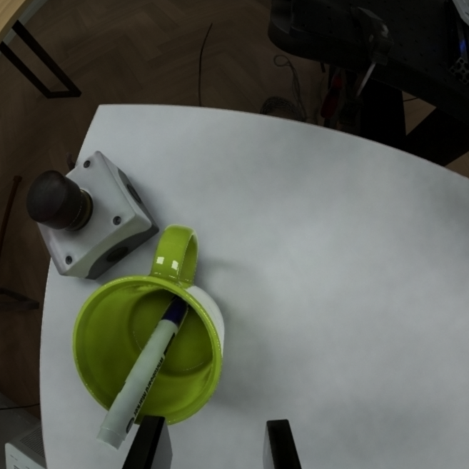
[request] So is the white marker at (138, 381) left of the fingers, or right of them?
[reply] left
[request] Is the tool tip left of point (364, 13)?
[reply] Yes
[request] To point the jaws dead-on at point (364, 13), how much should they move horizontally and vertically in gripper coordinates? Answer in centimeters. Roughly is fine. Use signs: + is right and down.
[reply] (14, -29)
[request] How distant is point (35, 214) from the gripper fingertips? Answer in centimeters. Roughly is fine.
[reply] 16
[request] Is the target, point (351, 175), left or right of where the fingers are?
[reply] right
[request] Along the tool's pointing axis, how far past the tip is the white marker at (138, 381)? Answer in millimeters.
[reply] 53
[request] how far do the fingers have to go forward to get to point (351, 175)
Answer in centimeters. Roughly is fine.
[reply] 18
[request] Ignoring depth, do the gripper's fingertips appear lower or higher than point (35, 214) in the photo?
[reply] Lower
